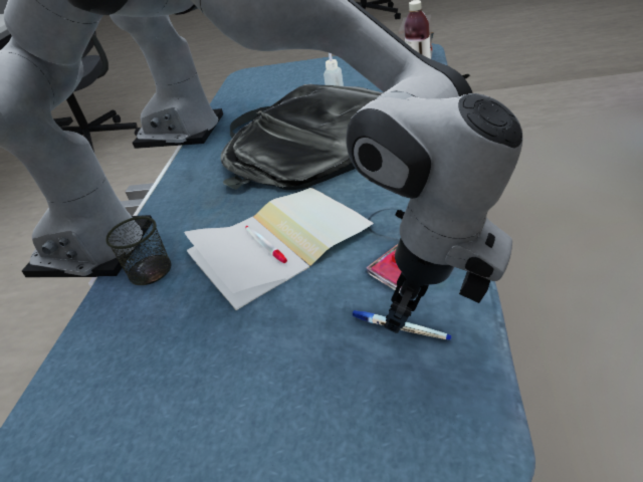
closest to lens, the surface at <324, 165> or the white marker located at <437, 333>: the white marker located at <437, 333>
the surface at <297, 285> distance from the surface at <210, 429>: 10.9 in
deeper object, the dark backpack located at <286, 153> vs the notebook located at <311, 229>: the dark backpack
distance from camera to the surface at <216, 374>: 29.3 in
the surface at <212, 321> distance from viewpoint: 32.6 in
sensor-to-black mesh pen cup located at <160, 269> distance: 37.5 in
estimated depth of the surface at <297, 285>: 34.0 in
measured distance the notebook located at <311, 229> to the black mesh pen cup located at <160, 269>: 11.5 in
